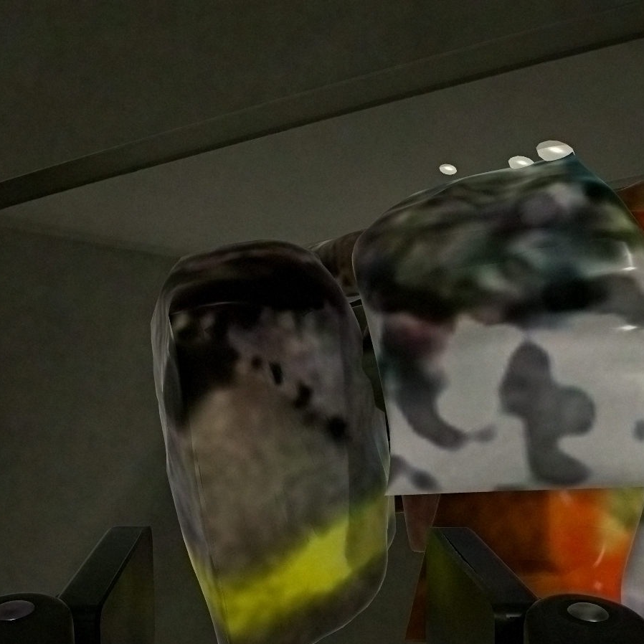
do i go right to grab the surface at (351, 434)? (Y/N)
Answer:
Y
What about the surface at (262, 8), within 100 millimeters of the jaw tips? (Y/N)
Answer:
N
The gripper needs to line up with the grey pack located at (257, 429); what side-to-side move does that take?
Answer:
left: 5 millimeters
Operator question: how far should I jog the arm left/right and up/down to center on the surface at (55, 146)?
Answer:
left: 82 millimeters, then up: 110 millimeters
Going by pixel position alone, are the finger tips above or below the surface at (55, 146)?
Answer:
below
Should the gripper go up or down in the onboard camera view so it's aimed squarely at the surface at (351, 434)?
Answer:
up
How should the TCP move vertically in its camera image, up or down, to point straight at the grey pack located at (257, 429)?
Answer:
up
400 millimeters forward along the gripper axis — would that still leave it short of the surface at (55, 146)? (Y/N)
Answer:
N
